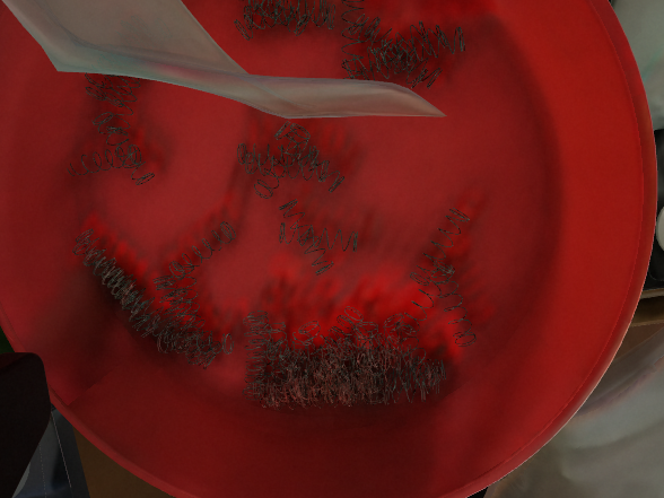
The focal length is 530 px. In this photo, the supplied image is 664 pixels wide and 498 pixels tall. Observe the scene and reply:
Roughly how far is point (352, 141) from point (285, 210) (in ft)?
0.125

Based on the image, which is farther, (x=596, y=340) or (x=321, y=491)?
(x=321, y=491)

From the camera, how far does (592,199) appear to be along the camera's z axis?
0.556ft

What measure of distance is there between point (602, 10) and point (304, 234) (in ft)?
0.391

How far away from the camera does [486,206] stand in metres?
0.197

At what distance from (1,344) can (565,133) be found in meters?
0.278

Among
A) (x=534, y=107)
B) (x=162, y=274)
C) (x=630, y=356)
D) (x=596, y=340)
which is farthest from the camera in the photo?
(x=630, y=356)

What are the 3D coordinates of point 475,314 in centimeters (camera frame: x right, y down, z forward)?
(5.6, 2.5, 20.7)

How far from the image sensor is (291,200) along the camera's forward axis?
21.1 cm

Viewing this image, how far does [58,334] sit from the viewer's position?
0.210 metres

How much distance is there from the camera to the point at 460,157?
0.196 m

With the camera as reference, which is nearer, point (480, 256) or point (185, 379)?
point (480, 256)

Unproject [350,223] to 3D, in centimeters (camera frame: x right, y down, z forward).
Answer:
(0.7, -1.0, 20.8)

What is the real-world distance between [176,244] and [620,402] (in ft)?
0.870

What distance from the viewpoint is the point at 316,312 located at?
0.219 meters

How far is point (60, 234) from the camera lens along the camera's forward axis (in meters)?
0.218

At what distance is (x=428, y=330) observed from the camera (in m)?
0.212
